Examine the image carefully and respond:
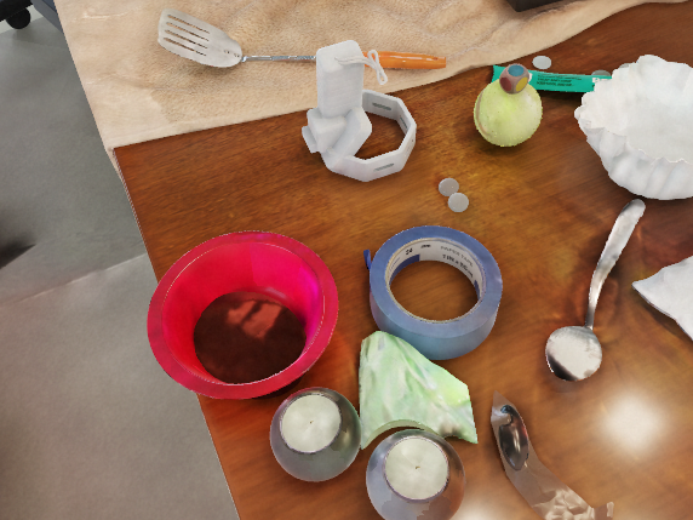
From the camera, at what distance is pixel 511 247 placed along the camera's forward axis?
585 millimetres

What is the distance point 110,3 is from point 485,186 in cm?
49.6

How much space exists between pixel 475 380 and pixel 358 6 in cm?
46.0

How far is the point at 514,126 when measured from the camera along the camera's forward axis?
60.3cm

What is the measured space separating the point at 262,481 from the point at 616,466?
0.261 meters

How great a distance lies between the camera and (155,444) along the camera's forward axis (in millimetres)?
1300

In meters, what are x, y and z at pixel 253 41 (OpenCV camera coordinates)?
(-0.103, -0.243, 0.731)

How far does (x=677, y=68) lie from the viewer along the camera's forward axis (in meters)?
0.625

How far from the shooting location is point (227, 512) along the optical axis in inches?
48.31

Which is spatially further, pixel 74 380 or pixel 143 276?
pixel 143 276

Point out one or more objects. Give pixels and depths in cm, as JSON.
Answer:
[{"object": "blue tape roll", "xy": [417, 240], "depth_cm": 55.9}, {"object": "round container", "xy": [383, 496], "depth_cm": 42.6}, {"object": "red bowl", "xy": [247, 313], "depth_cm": 54.9}, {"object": "orange handled spatula", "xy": [227, 51], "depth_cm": 70.9}, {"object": "light grey plastic gadget", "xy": [333, 129], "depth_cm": 59.9}]

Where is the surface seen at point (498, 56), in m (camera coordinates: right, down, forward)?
(0.164, -0.219, 0.704)

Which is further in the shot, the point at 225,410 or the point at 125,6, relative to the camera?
the point at 125,6

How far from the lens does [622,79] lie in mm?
635

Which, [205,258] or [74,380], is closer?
[205,258]

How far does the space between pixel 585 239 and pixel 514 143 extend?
0.113 m

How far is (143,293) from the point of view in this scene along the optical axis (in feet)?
4.862

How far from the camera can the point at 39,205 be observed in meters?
1.626
